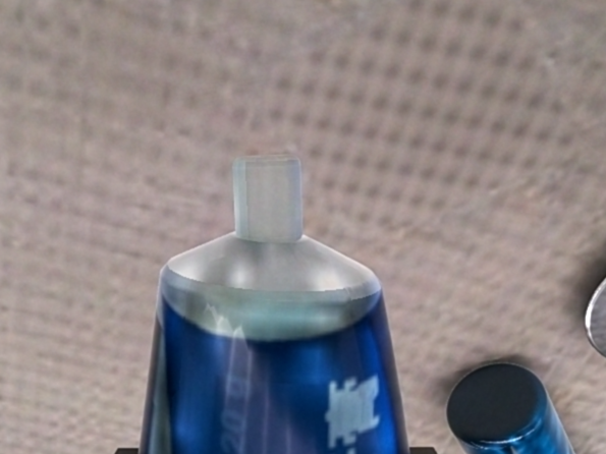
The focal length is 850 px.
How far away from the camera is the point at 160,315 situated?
0.426 feet

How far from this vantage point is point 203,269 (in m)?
0.127

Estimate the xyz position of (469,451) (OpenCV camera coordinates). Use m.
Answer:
(0.066, 0.089, 0.334)

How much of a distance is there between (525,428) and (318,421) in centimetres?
21.9

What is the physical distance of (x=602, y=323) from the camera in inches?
12.42

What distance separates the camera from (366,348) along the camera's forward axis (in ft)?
0.417

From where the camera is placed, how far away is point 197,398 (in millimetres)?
124

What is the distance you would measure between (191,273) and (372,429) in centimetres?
3.6

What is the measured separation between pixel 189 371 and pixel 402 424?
0.120 feet

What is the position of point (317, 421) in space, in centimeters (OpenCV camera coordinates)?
(0.2, 2.9, 12.3)

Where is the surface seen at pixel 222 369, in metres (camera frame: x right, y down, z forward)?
(-0.012, 0.021, 0.122)

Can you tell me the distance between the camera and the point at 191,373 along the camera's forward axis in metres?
0.124

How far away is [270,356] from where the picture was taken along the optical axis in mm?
121

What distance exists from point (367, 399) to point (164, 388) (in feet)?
0.101

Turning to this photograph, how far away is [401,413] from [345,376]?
0.017 m

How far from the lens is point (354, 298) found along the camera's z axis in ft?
0.412

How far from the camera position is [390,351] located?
0.439 feet
